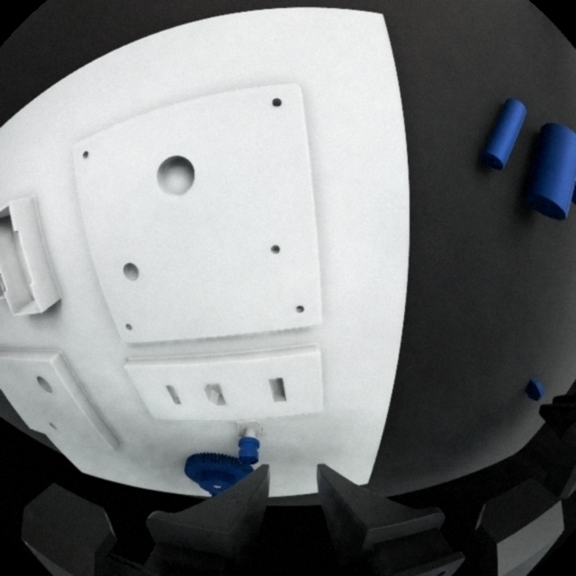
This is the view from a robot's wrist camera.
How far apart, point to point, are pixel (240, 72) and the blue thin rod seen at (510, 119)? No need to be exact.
Approx. 15 centimeters.
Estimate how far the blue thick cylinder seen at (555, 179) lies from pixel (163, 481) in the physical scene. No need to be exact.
Approx. 42 centimeters.
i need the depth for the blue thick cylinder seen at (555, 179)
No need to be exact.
Approx. 8 centimeters.
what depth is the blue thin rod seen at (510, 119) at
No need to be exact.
Approx. 8 centimeters.
